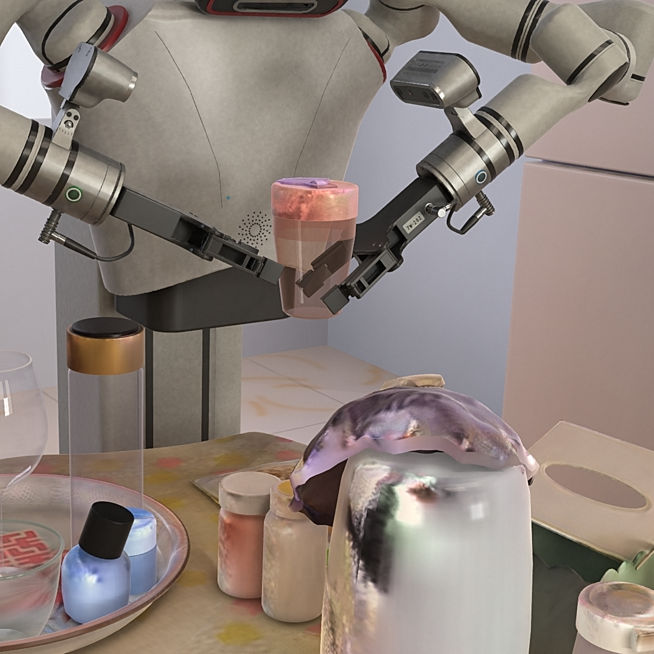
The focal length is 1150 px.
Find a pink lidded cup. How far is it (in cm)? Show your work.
Position in the image: (310, 269)
Opposite edges: (312, 319), (314, 221)
Size in the image = √((314 - 312)² + (319 - 221)²) = 98 px
Actual size ≈ 8.9 cm
Distance = focal length × actual size / size in the image = 1150 × 8.9 / 98 = 104.4 cm
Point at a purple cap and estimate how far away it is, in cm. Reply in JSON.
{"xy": [449, 417], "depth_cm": 73.1}
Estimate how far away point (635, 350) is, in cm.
234.9
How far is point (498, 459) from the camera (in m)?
0.730
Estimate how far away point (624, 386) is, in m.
2.382
